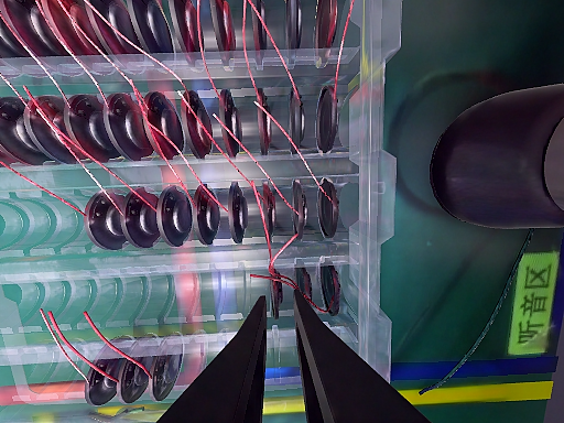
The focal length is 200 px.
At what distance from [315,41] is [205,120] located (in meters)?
0.09

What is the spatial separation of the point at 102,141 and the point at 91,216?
45 millimetres

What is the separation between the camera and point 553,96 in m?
0.10

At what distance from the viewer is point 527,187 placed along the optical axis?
0.346 ft

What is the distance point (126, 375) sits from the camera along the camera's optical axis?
0.13m

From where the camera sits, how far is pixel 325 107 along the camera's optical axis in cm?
12.4

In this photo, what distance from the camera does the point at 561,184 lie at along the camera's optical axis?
0.09 meters

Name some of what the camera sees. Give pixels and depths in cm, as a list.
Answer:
- speaker [142, 220]: 11.9 cm
- green label [538, 296]: 17.2 cm

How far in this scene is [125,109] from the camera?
111 millimetres

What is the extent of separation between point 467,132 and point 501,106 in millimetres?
20

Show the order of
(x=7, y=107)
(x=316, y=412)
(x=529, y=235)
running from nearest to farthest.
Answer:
(x=316, y=412), (x=7, y=107), (x=529, y=235)

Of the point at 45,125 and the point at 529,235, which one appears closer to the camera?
the point at 45,125

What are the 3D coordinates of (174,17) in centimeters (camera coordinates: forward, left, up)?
(9.7, 5.3, 9.7)

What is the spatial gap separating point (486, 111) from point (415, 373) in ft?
0.72

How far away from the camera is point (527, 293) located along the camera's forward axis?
17.1cm

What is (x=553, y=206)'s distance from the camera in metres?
0.10

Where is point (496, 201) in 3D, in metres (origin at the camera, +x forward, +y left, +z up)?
(0.120, -0.132, 0.006)

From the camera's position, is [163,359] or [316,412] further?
[163,359]
